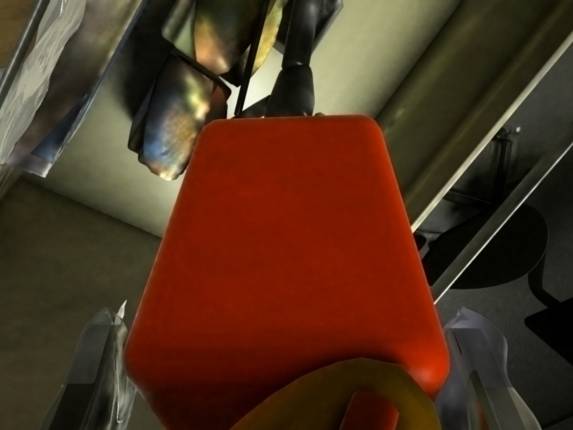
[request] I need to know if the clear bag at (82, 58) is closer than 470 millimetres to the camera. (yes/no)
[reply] yes
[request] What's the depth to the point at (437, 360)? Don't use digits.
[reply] seventy-eight millimetres
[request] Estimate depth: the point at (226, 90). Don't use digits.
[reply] three hundred thirty-nine millimetres
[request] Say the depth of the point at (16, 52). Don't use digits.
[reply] one hundred fifty-nine millimetres
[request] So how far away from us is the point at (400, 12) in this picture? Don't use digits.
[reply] four hundred forty-eight millimetres
